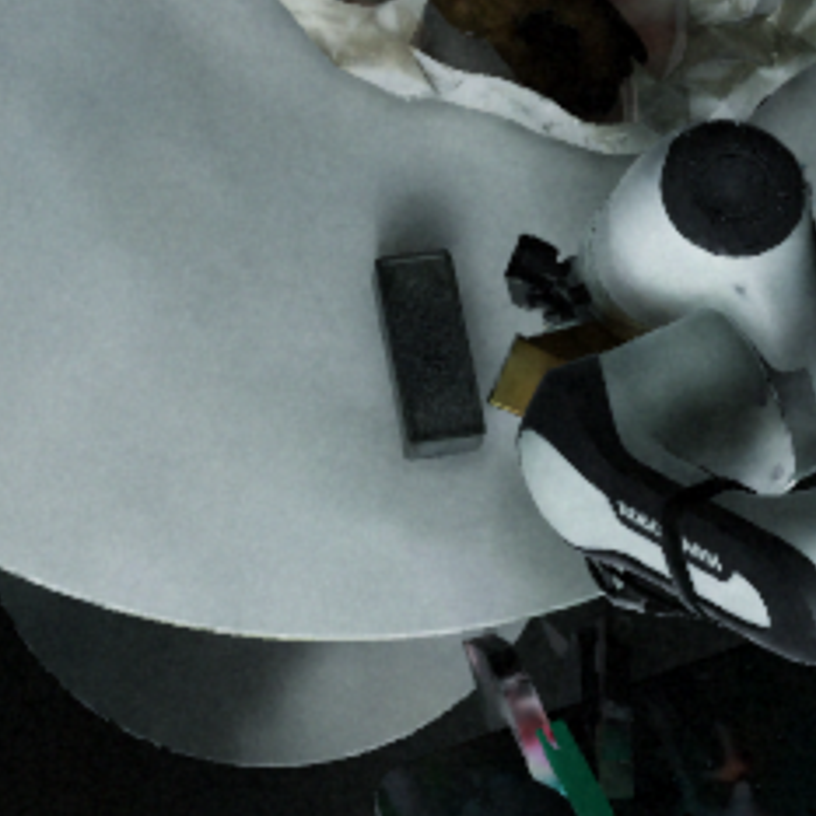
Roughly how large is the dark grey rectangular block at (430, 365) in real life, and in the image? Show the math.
Actual span: about 13.1 cm
Edge pixels: (409, 252), (447, 454)
Apparent span = sqrt((447 - 409)^2 + (454 - 252)^2) = 206 px
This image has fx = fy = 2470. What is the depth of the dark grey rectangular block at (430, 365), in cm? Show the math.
Distance = focal length * actual span / apparent span = 2470 * 13.1 / 206 = 157.1 cm
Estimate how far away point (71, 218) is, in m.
1.53
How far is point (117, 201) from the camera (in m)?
1.54
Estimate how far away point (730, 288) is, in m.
1.16
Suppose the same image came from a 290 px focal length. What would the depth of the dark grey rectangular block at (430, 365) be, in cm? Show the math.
Distance = focal length * actual span / apparent span = 290 * 13.1 / 206 = 18.4 cm
